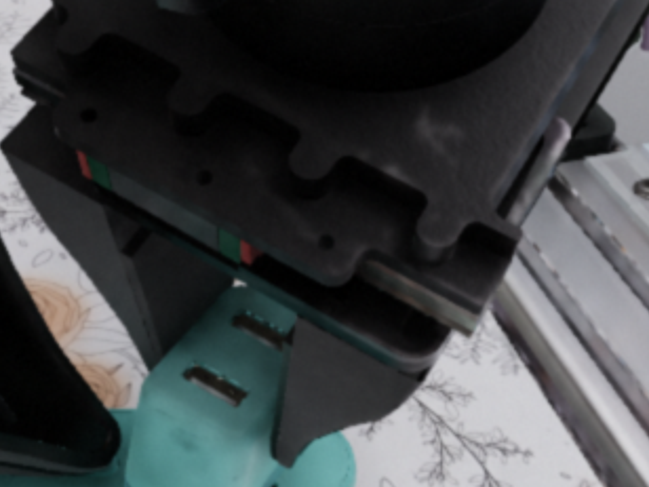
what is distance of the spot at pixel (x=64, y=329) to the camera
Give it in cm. Approx. 33.9 cm.
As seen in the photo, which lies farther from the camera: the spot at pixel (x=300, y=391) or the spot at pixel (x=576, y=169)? The spot at pixel (x=576, y=169).
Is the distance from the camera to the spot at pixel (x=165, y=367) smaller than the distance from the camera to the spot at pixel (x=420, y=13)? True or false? False.
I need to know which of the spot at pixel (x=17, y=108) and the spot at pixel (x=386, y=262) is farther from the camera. The spot at pixel (x=17, y=108).
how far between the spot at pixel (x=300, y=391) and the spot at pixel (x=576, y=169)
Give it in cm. Approx. 26.7 cm.
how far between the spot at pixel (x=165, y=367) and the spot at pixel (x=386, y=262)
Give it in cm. Approx. 7.9 cm.
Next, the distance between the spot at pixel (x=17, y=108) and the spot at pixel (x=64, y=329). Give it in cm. Approx. 14.0 cm.
